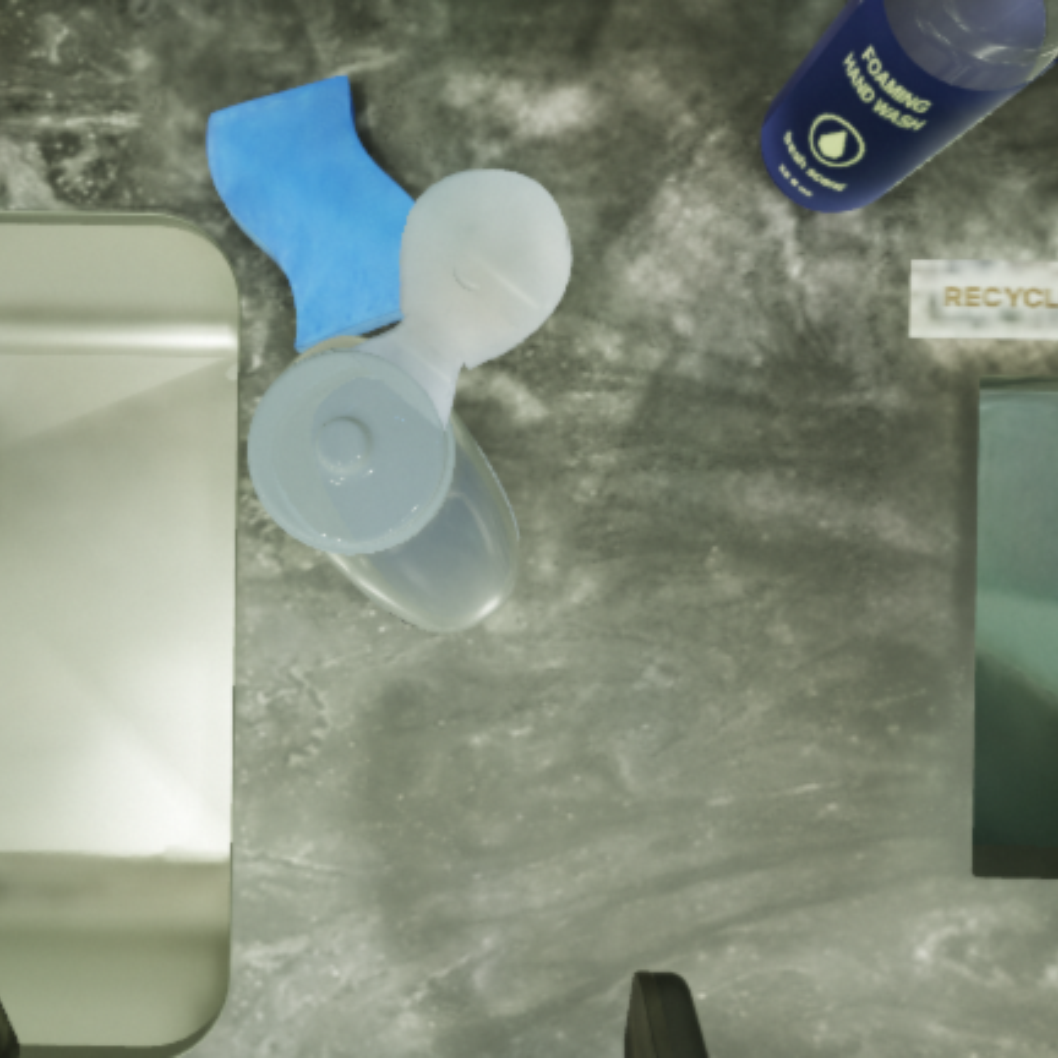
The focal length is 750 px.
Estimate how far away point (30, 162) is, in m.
0.349
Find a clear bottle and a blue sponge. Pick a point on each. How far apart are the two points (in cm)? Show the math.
Clear bottle: at (329, 466), depth ≈ 10.7 cm
Blue sponge: at (336, 202), depth ≈ 32.9 cm
Offset across the image ≈ 13.7 cm
Depth offset = 32.9 - 10.7 = 22.2 cm
Distance = √(offset across the image² + depth offset²) = √(13.7² + 22.2²) = 26.1 cm
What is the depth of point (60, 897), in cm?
48.1
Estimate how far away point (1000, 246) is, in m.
0.348
